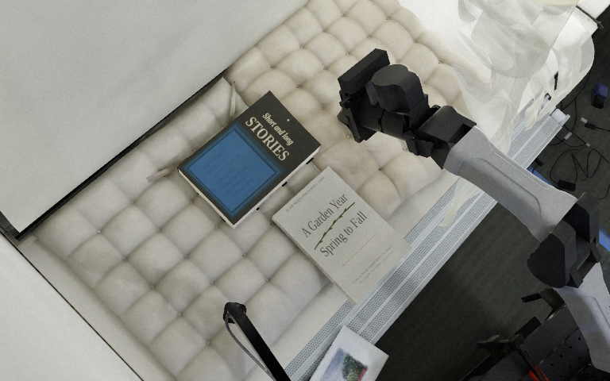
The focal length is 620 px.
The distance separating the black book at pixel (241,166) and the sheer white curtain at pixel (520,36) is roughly 55.2 centimeters.
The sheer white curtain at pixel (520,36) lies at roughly 110.7 centimeters from the camera.
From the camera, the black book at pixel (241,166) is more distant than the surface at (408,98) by 14.3 centimeters.
